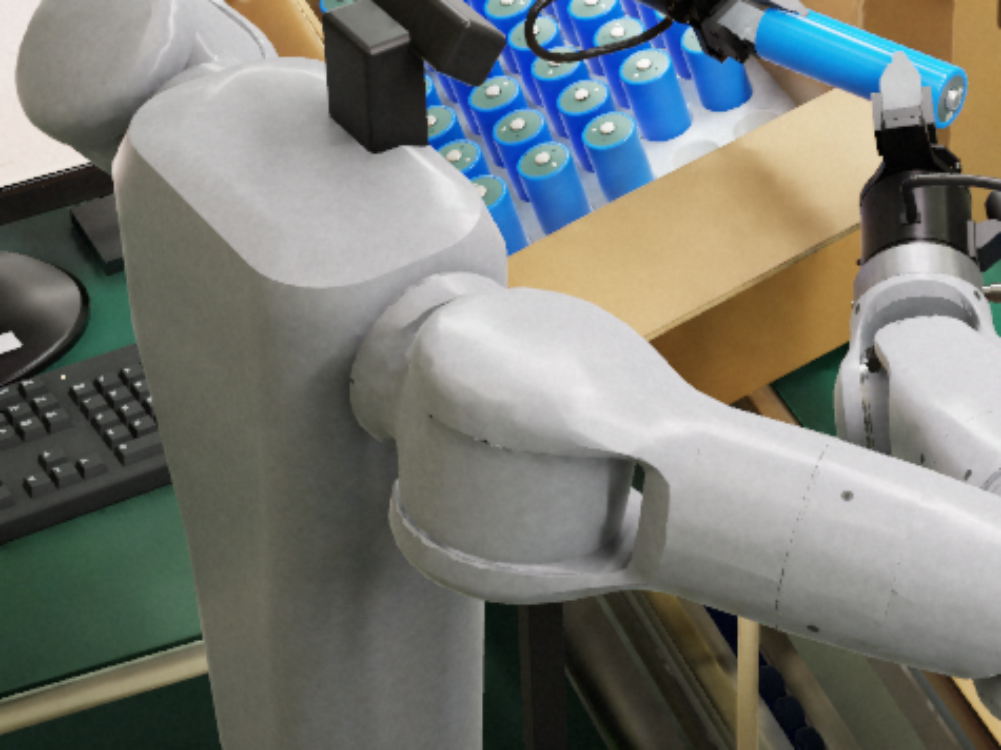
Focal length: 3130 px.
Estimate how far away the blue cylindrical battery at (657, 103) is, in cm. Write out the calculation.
True size: about 6.9 cm
Edges: (639, 50), (670, 138)
Size in the image = sqrt((670 - 639)^2 + (138 - 50)^2) = 93 px
Distance from the camera = focal length * true size / size in the image = 3130 * 6.9 / 93 = 232.2 cm
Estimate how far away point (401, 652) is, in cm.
167.9
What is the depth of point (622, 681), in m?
2.602
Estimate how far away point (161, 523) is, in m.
2.162
